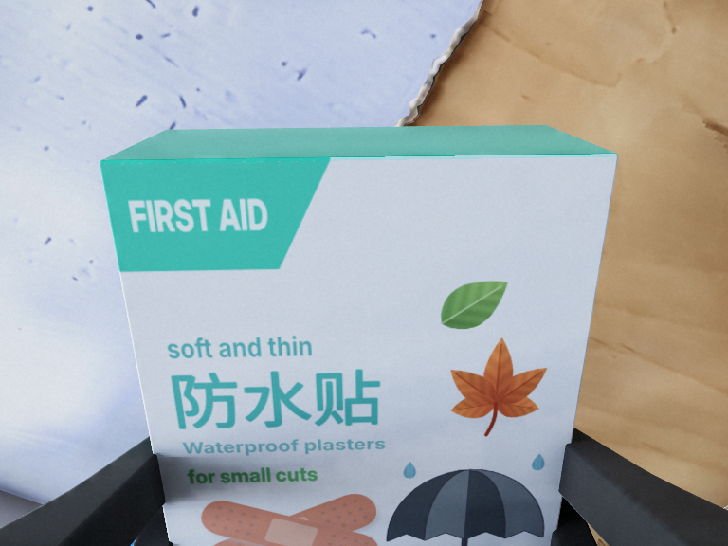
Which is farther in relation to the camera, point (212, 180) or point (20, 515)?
point (20, 515)

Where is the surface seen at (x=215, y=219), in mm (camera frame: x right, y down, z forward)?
(-20, -7, 74)

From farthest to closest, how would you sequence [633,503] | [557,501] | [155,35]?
[155,35], [557,501], [633,503]

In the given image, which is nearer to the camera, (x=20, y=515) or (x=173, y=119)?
(x=173, y=119)

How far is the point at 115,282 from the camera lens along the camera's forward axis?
20.5cm

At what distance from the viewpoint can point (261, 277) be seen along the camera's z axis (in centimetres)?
7.8

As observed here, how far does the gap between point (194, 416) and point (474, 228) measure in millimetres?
51

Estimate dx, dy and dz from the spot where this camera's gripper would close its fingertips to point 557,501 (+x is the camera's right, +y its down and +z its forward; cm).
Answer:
(3.3, 0.6, -1.8)

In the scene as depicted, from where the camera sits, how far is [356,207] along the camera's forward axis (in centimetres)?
7.4

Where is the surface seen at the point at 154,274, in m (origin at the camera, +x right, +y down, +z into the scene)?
(-0.029, 0.000, 0.077)

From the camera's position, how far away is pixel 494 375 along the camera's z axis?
85 mm

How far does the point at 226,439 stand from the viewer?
0.088m

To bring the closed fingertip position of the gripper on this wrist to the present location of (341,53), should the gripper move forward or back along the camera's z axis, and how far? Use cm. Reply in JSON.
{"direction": "forward", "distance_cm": 5.1}

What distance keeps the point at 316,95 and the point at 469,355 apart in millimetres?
113

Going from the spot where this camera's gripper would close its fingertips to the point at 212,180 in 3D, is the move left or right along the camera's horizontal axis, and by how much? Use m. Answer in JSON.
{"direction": "left", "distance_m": 0.019}

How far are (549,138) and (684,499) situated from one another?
5.2 centimetres

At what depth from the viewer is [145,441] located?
0.094 m

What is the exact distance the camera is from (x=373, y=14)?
158mm

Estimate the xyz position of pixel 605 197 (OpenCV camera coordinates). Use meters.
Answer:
(0.032, -0.010, 0.075)

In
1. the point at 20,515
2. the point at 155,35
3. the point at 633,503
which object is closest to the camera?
the point at 633,503

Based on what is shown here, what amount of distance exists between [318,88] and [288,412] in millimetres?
113

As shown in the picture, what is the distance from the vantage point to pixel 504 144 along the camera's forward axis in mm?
80

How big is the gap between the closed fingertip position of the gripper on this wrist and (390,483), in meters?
0.021

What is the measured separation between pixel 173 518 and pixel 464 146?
3.00 inches

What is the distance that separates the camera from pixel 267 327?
0.081m
